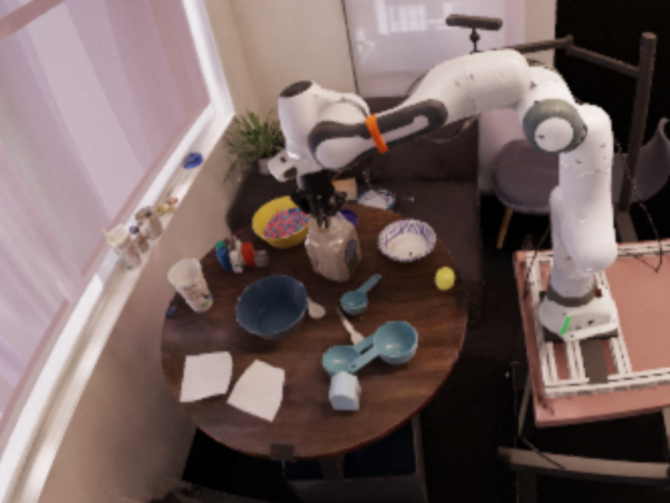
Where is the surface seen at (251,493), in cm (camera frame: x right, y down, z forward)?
(-37.0, 102.4, 190.9)

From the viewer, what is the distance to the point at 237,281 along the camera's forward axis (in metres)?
1.301

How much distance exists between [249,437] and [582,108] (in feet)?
3.051

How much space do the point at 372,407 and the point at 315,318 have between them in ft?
0.876

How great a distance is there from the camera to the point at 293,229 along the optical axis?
136.3 cm

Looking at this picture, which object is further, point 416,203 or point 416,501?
point 416,203

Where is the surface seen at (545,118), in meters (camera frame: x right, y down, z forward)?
(0.349, -0.217, 0.744)

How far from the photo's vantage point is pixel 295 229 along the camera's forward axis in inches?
53.74

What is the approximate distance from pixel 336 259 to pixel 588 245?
1.871ft

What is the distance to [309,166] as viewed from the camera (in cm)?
99.3

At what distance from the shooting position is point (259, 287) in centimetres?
120.0

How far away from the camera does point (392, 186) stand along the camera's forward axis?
8.338 ft

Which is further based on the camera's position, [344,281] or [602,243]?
[344,281]

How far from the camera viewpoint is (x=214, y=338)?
1178 millimetres

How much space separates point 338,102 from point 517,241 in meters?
2.000

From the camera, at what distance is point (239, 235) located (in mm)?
1434

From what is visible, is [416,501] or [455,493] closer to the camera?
[416,501]
